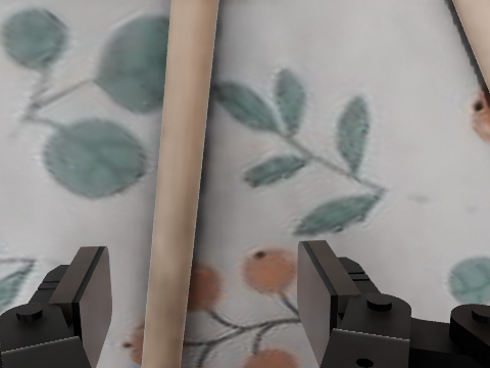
Q1. Along the approach direction, how far is the wooden stick at (197, 52) past the fingertips in millimeters? Just the number.
A1. 48

Q2. What is the forward (approach-axis) distance from the jaw tips to the point at (458, 218) in millimeters? Just the number.
A2. 63

Q3. Q: in the tool frame, how should the end effector translate to align with the wooden stick at (197, 52) in millimeters? Just the number. Count left and up as positive.
A3. [2, 59]

Q4. Distance and direction, both horizontal and vertical, from the gripper's aim to the point at (419, 89) in millimeters? Just the number. Positive means left and up.
A4. [-78, 46]

Q5. For a straight-on approach to the point at (137, 355), what lateral and vertical repositioning does the gripper need first in millimeters? Just the number. Use signs: + is left and up.
A5. [26, -60]

Q6. Relative to my gripper, is the point at (458, 218) on the left or the right?
A6. right

Q7. How much approach distance remains between the fingertips and the point at (419, 89) in millimeters? Just the number.
A7. 63

